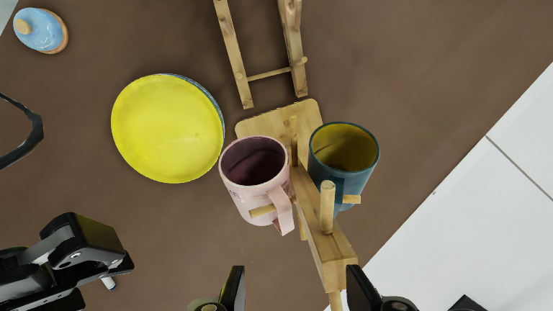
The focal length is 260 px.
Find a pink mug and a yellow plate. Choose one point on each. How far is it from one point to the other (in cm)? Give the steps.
Pink mug: at (263, 156), depth ≈ 35.6 cm
Yellow plate: at (158, 109), depth ≈ 43.5 cm
Difference across the image ≈ 19.6 cm
Depth difference = 43.5 - 35.6 = 7.9 cm
Total distance = √(difference across the image² + depth difference²) = √(19.6² + 7.9²) = 21.1 cm
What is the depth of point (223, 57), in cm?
44.6
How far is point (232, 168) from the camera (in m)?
0.340
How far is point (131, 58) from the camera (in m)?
0.434
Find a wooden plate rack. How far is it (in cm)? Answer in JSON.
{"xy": [294, 51], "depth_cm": 41.4}
